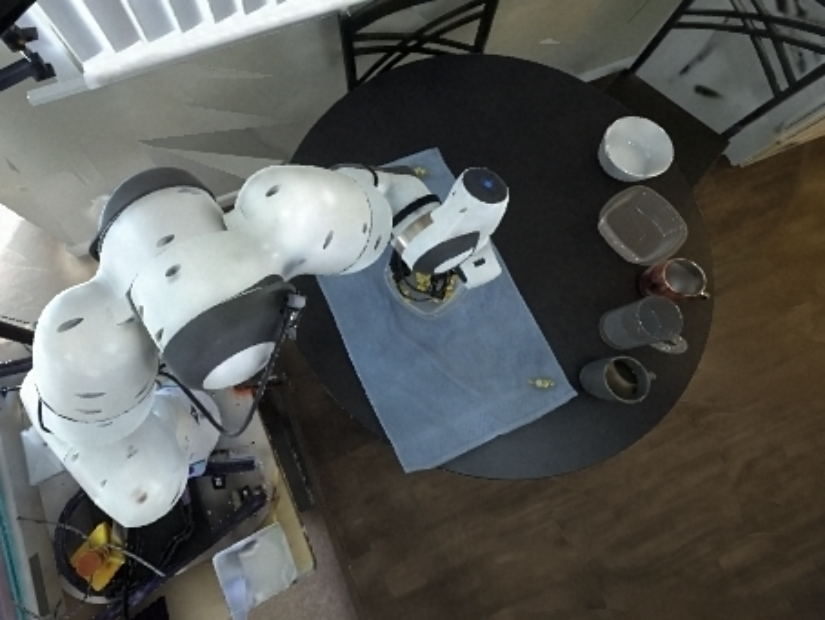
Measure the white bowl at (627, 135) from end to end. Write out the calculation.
Real span ≈ 16.3 cm
Edge pixels: (603, 134), (668, 167)
Span in the image = √((668 - 603)² + (167 - 134)²) = 73 px
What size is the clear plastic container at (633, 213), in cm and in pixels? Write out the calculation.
Real span ≈ 16.4 cm
Edge pixels: (616, 252), (666, 201)
Span in the image = √((666 - 616)² + (252 - 201)²) = 71 px
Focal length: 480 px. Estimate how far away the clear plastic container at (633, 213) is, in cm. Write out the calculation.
Distance = focal length · real span / span in the image = 480 · 16.4 / 71 = 110.9 cm
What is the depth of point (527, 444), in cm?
100.6
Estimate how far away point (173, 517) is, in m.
0.894
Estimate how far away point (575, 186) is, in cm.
119.3
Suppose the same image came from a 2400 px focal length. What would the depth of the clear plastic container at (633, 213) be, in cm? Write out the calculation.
Distance = focal length · real span / span in the image = 2400 · 16.4 / 71 = 554.4 cm
